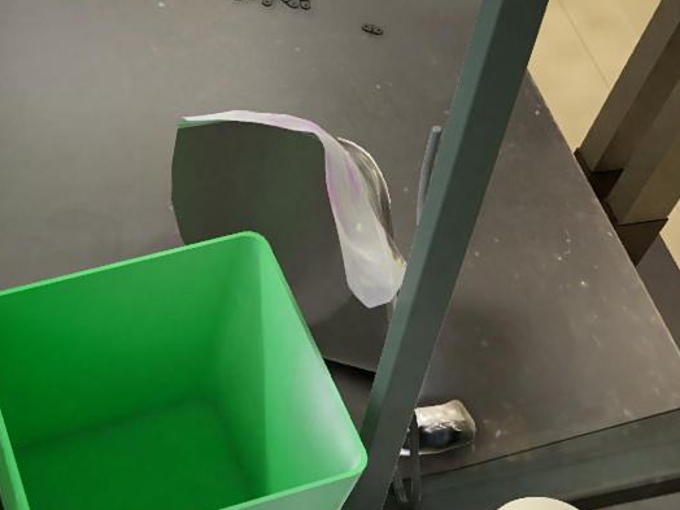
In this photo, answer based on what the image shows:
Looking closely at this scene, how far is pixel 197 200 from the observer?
0.922 m

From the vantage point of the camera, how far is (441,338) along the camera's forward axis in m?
1.065

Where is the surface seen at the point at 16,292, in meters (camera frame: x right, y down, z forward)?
(-0.205, 0.024, 0.766)

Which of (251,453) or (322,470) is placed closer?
(322,470)

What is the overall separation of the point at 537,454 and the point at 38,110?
1.785 feet

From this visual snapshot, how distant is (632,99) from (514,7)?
3.565 feet

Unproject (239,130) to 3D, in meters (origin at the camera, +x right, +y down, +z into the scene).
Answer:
(-0.073, -0.090, 0.883)

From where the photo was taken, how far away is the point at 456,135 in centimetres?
65.7

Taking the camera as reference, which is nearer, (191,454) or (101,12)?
(191,454)

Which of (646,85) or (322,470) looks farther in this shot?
(646,85)

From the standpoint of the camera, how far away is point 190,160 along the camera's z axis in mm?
892

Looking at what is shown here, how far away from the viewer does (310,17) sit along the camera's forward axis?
1275mm

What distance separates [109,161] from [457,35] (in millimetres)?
416

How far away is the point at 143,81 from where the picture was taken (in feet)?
3.847

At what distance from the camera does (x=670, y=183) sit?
1652 mm

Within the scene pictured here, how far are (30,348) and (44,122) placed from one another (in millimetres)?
354

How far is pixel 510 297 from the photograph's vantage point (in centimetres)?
110.8

